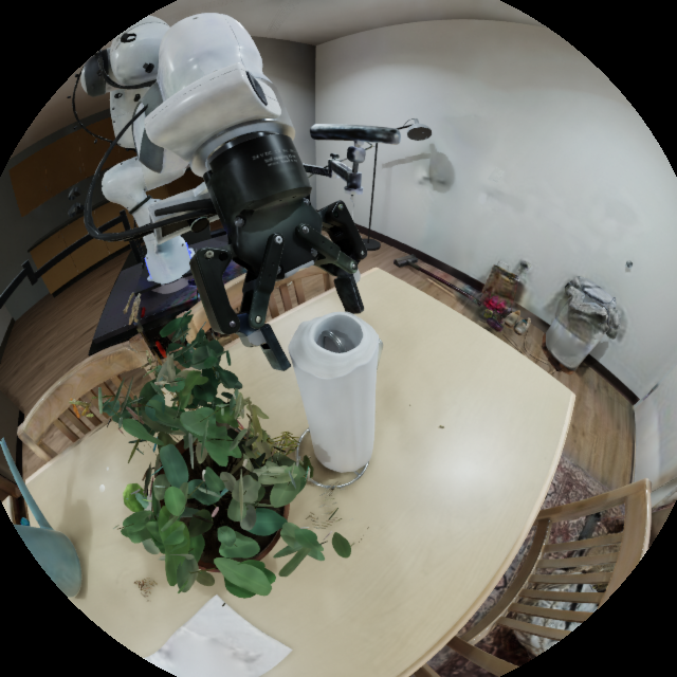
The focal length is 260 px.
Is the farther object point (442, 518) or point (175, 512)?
point (442, 518)

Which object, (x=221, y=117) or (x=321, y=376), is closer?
(x=221, y=117)

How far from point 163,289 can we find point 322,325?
2.273 feet

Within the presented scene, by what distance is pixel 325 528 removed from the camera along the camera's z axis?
319mm

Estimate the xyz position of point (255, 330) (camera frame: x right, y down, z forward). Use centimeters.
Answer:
(-5.7, -0.5, 17.1)

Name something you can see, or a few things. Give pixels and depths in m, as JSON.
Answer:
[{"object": "potted plant", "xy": [246, 482], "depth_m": 0.216}, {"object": "white paper towel roll", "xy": [349, 439], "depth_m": 0.277}, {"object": "dining chair", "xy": [538, 542], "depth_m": 0.395}]

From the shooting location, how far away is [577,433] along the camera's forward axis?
1075mm

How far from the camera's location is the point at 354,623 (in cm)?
20.6

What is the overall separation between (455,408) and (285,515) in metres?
0.378

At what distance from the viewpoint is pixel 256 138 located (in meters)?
0.127

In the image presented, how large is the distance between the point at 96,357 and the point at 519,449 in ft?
3.038

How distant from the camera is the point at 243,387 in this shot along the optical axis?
1.656ft

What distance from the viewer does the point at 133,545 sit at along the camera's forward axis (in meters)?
0.243

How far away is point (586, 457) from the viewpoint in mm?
946

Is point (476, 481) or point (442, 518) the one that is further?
point (476, 481)

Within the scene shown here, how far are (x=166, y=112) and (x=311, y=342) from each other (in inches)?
7.23

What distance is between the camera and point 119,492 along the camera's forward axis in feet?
1.005

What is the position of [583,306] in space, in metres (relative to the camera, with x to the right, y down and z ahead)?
(1.648, -0.217, 1.175)
